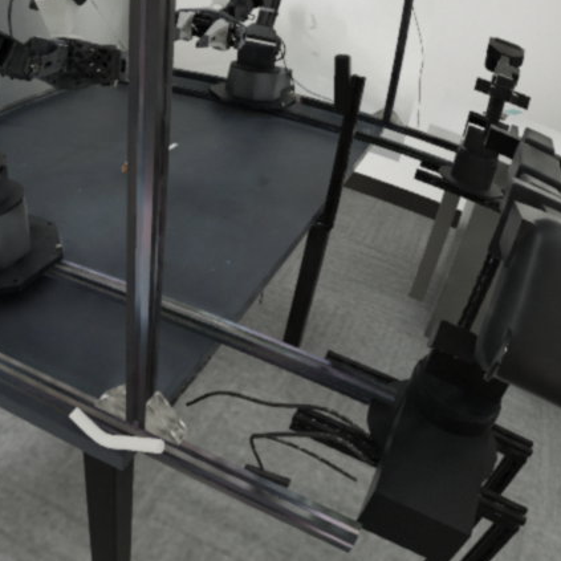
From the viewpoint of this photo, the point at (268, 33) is 1.340 m away.
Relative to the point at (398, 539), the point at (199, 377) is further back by 1.190 m.
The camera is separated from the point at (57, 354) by 0.570 m.
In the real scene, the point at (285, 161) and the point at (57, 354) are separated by 0.692 m, point to point.
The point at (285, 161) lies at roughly 1.136 m from the camera.
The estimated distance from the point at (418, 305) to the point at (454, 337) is 1.779 m.
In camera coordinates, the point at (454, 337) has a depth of 0.475 m.
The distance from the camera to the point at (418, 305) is 2.211 m.
